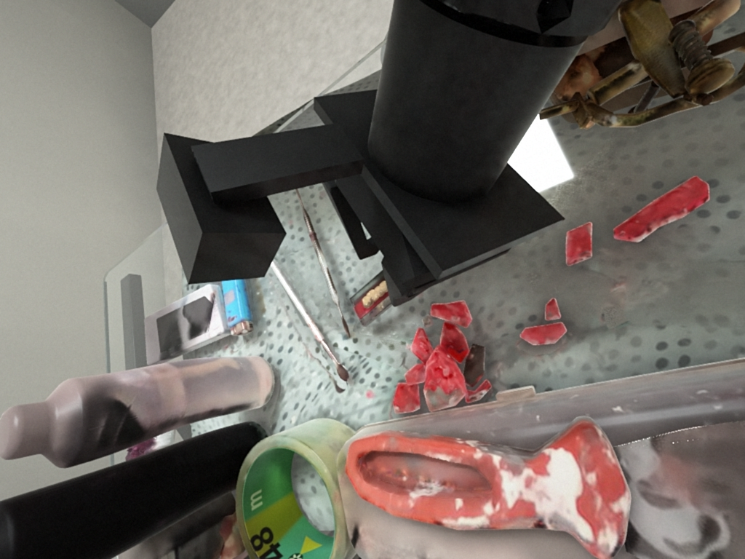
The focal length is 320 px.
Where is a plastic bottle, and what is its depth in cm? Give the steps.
Pixel: (134, 409)
Edge pixels: (122, 371), (145, 441)
Size in pixels = sqrt((145 - 122)**2 + (441 - 371)**2) = 74 px
Real size ~ 4.3 cm
Distance = focal length * real size / size in pixels = 320 * 4.3 / 74 = 18.6 cm
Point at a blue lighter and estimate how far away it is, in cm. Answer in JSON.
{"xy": [233, 302], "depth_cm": 29.7}
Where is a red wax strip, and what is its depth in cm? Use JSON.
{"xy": [643, 220], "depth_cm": 16.6}
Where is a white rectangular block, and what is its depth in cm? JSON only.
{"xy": [176, 325], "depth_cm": 33.4}
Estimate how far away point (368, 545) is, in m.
0.16
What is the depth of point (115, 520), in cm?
17.1
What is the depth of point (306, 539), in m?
0.23
